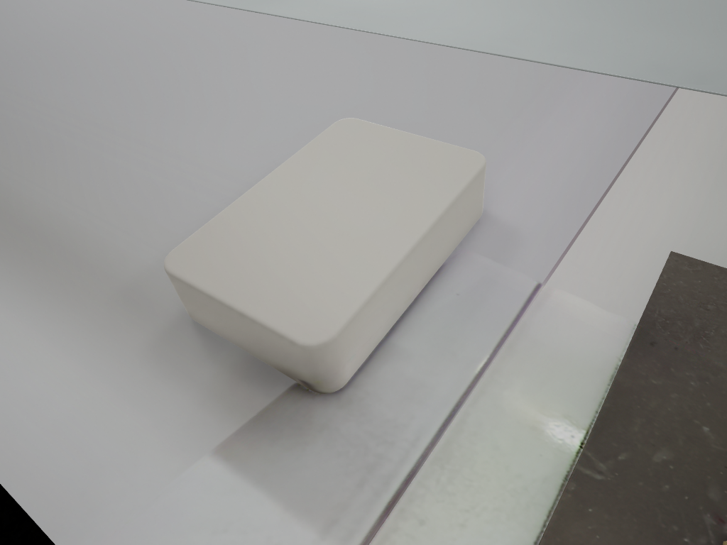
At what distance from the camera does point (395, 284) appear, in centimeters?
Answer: 32.9
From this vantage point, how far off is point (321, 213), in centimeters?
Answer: 36.3
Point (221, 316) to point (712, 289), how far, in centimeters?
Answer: 31.8
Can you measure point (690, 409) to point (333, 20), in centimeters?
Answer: 66.3
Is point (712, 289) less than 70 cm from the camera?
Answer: yes
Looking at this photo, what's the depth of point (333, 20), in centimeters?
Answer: 74.3
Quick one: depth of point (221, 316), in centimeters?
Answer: 33.2
